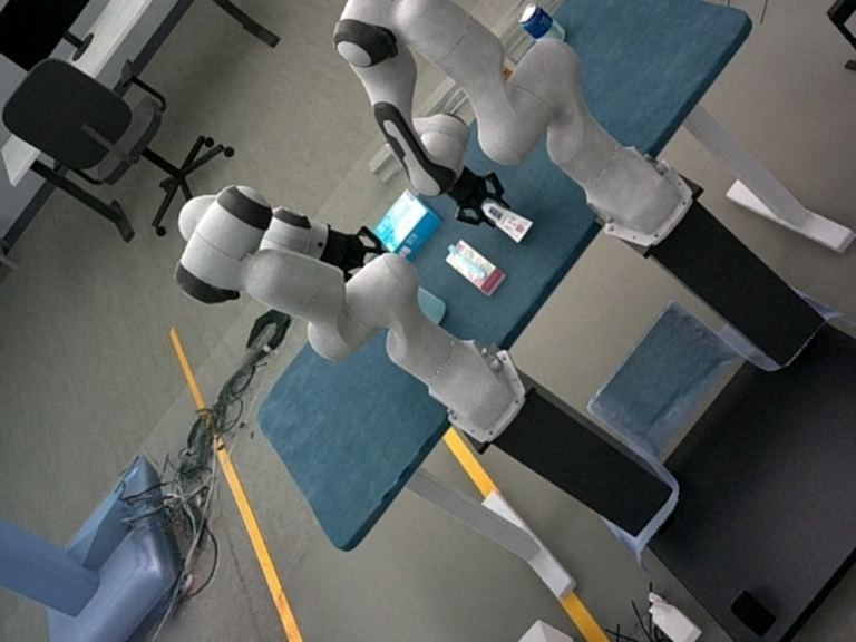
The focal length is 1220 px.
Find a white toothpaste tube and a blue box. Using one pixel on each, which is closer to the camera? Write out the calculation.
White toothpaste tube: pixel (521, 224), depth ~ 268.3 cm
Blue box: pixel (418, 223), depth ~ 298.2 cm
Compare the depths: 268.3 < 298.2
Closer to the camera: white toothpaste tube
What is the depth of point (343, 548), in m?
2.61
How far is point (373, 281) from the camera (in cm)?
227.6
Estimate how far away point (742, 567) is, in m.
2.67
